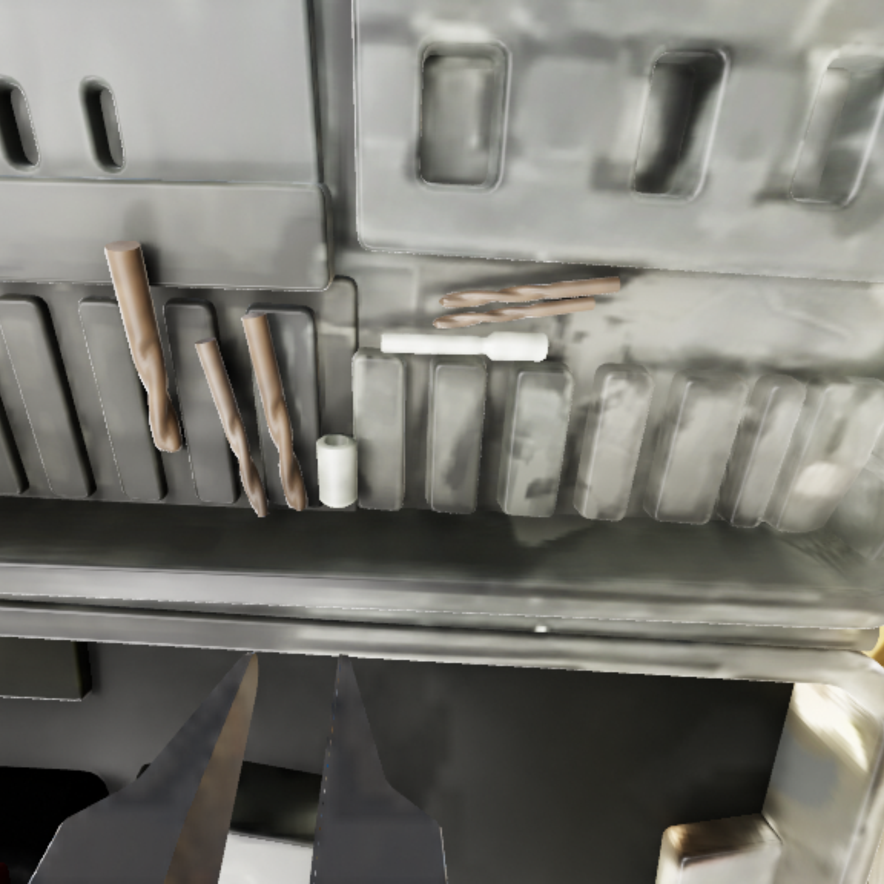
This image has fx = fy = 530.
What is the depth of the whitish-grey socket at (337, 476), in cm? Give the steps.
True size ≈ 1.9 cm
Endpoints: (335, 432), (340, 507)
Apparent size = √((340 - 335)² + (507 - 432)²) = 75 px
Depth = focal length · true size / apparent size = 530 · 1.9 / 75 = 13.4 cm
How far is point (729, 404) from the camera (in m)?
0.127
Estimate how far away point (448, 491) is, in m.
0.139
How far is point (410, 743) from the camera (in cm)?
17.1
